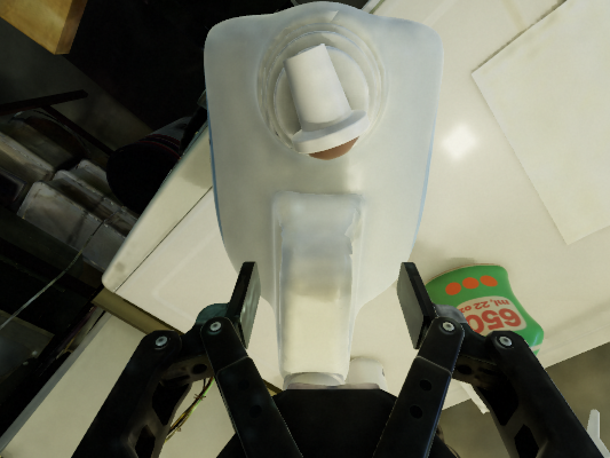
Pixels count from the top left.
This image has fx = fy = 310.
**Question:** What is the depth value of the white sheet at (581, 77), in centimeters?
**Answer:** Estimated at 30.3 centimeters.

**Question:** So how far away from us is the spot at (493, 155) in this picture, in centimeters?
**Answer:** It's about 35.7 centimeters away.

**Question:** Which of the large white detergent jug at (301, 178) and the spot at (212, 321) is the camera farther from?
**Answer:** The large white detergent jug at (301, 178), by depth.

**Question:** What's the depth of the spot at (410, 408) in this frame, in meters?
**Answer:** The spot at (410, 408) sits about 0.086 meters away.

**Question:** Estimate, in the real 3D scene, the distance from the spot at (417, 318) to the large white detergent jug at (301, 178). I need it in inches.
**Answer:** It comes to 3.8 inches.

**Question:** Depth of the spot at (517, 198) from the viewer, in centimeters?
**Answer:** The camera is 38.4 centimeters from the spot at (517, 198).

